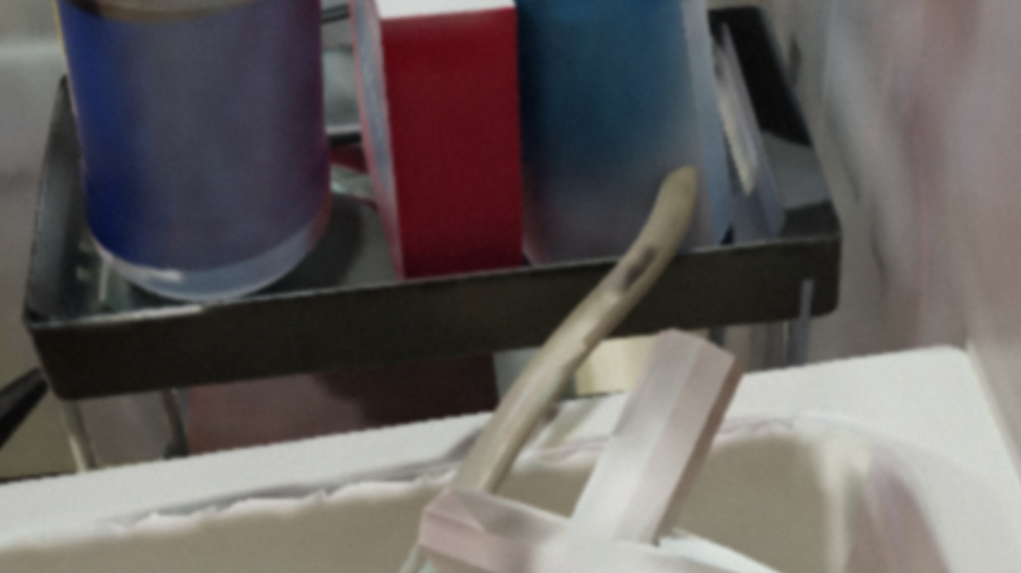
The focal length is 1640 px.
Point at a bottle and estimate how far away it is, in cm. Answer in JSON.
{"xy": [183, 10], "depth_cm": 60.3}
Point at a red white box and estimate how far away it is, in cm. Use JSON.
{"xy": [439, 63], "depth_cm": 61.3}
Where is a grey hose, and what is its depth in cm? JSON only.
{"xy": [679, 204], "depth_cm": 64.8}
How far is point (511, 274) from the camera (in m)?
0.660
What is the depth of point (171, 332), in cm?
65.5
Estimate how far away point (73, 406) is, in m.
0.679
